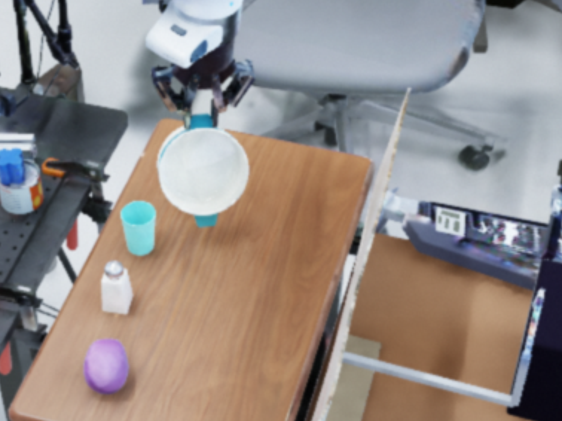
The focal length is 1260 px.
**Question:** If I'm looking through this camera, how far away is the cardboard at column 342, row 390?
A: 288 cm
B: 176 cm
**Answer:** B

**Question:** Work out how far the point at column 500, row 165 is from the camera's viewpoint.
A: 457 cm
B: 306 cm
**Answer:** B

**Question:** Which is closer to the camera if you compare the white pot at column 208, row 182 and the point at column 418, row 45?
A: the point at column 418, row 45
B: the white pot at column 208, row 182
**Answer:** B

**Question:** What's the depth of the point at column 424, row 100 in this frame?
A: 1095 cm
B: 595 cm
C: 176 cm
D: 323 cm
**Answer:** D

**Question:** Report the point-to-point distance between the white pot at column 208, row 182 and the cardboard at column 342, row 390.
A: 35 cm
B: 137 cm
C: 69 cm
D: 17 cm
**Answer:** A

